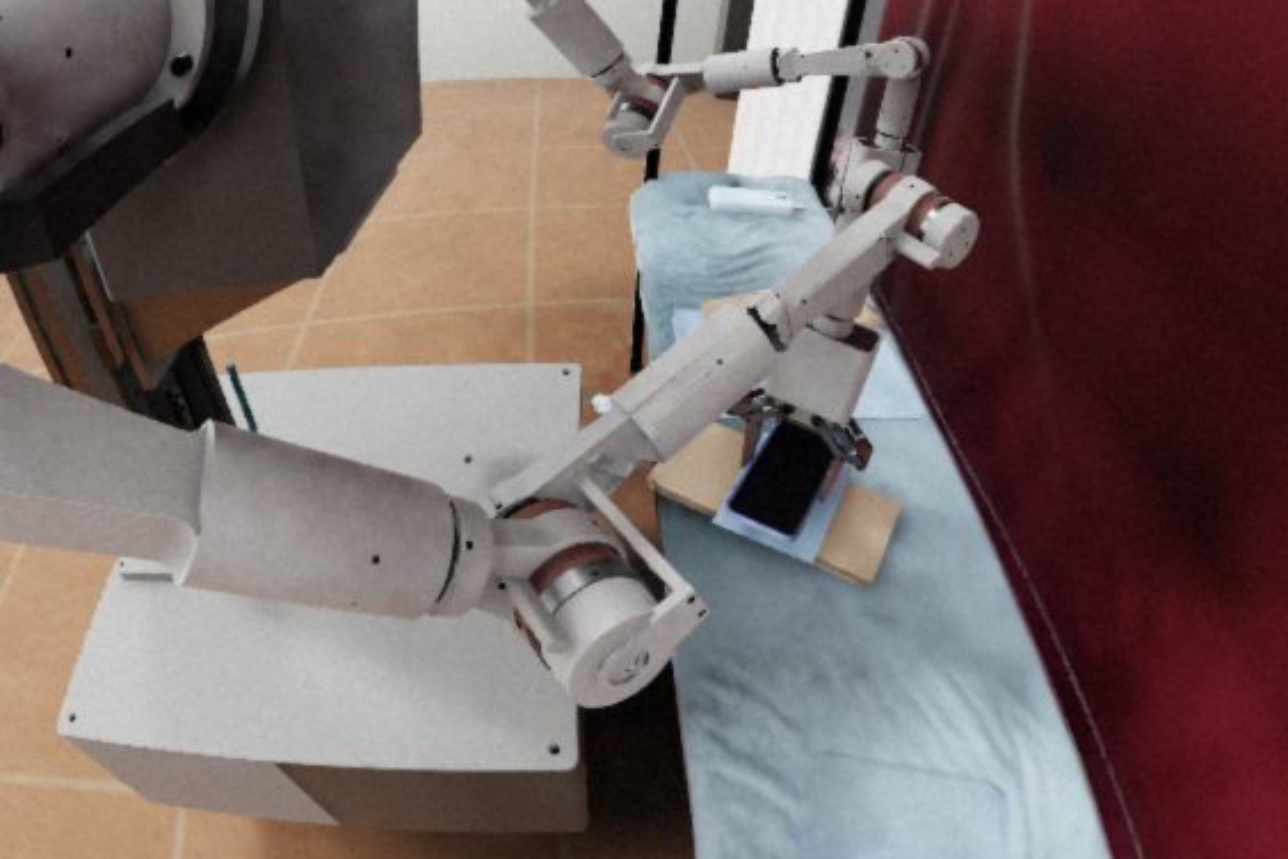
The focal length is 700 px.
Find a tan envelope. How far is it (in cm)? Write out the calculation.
Position in the image: (843, 544)
Endpoints: (831, 519), (885, 541)
Span in pixels = √((885 − 831)² + (541 − 519)²) = 58 px
Actual span ≈ 6.1 cm
Depth = focal length × actual span / span in pixels = 700 × 6.1 / 58 = 73.6 cm
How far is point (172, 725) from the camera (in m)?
0.495
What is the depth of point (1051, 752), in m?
0.574
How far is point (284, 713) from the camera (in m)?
0.533
